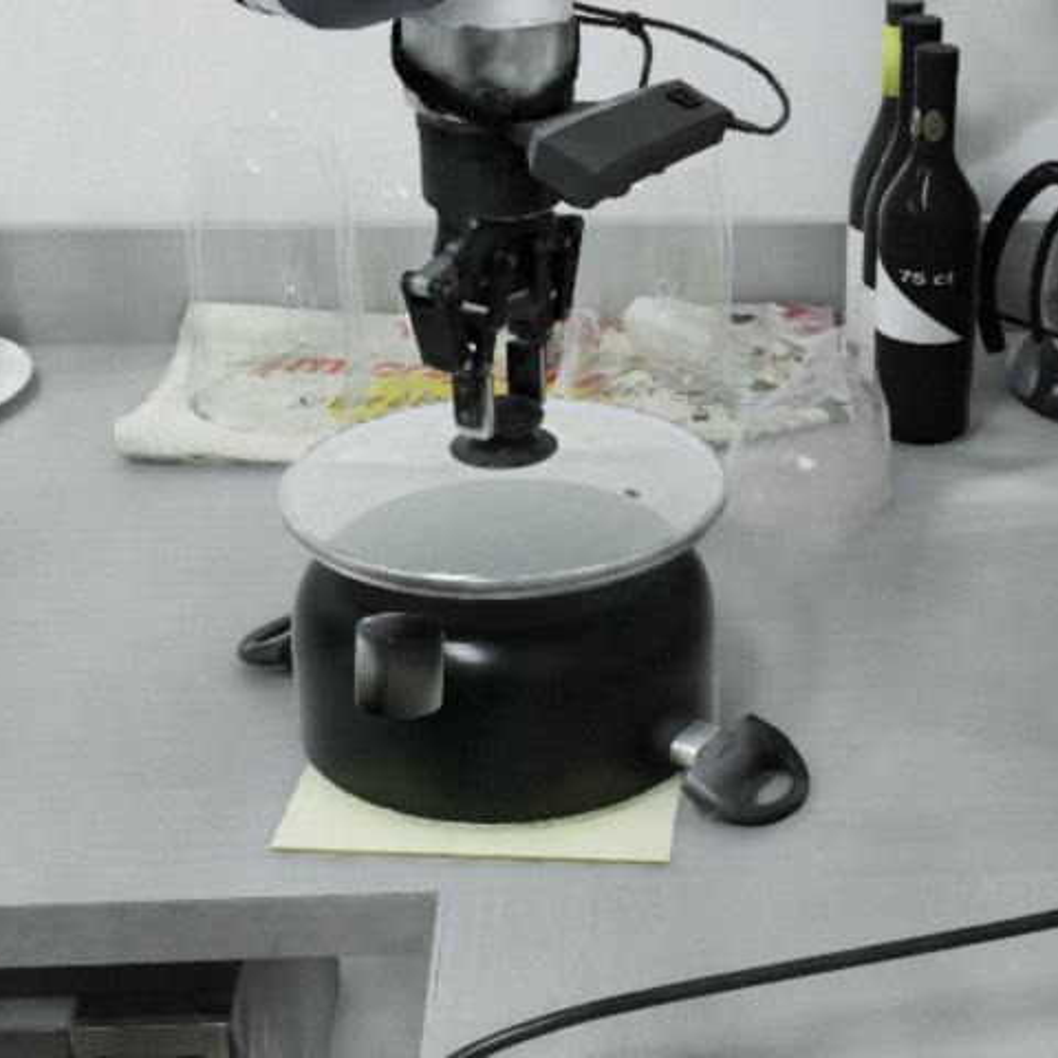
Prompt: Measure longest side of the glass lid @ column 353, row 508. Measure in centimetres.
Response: 24.2 centimetres.

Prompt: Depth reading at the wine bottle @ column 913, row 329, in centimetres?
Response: 158.2 centimetres.

